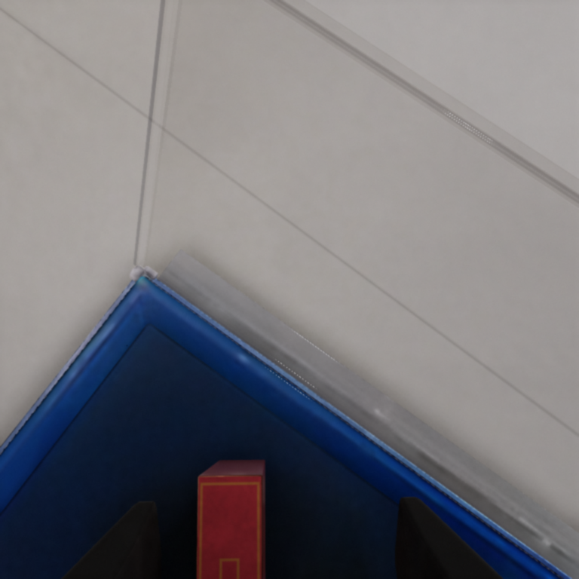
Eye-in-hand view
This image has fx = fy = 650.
I want to know how far the spot at pixel 33,108 is from the camera.
The spot at pixel 33,108 appears at a camera distance of 0.179 metres.
The spot at pixel 63,239 and the red rectangular block near 240,495: which is further from the camera?
Depth comparison of the spot at pixel 63,239 and the red rectangular block near 240,495: the farther is the spot at pixel 63,239.
I want to know how far the spot at pixel 23,129 is from the camera.
In this image, the depth of the spot at pixel 23,129 is roughly 0.178 metres.
